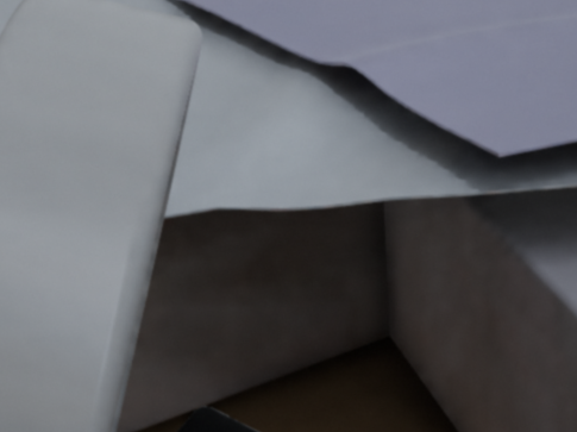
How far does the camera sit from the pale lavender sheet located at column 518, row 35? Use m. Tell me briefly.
Maybe 0.279 m.
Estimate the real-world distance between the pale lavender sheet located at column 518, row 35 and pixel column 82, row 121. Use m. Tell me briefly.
Approximately 0.155 m.
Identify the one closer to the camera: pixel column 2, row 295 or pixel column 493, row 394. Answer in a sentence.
Pixel column 2, row 295 is closer to the camera.
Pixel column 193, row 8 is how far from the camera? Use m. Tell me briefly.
About 0.342 m from the camera.
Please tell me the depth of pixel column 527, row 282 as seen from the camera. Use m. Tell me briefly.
About 0.264 m from the camera.
